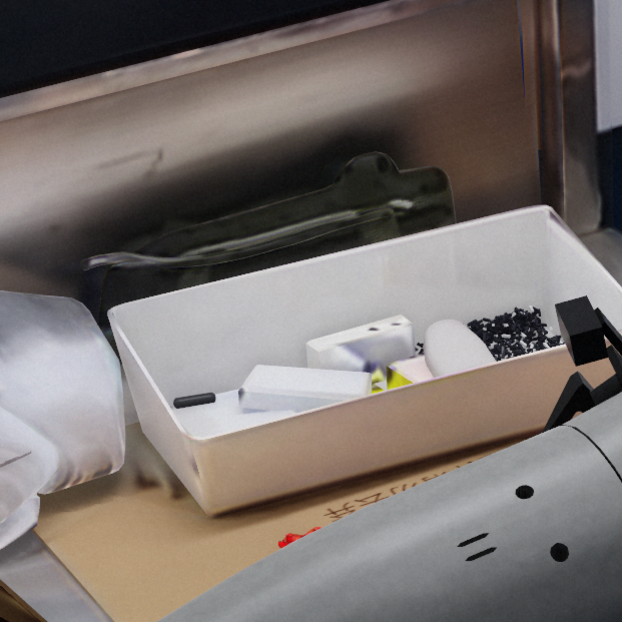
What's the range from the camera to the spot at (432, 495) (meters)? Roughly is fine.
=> 1.1 meters
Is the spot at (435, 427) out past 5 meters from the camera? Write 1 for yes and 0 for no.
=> 0
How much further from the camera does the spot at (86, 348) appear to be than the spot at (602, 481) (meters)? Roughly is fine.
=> 1.0 meters
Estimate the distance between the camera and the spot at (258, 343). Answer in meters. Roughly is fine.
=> 2.1 meters
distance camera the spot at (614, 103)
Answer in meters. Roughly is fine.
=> 2.4 meters
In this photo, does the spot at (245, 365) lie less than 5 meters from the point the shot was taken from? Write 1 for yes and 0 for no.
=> 1
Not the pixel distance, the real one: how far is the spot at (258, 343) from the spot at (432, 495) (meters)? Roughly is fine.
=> 1.0 meters
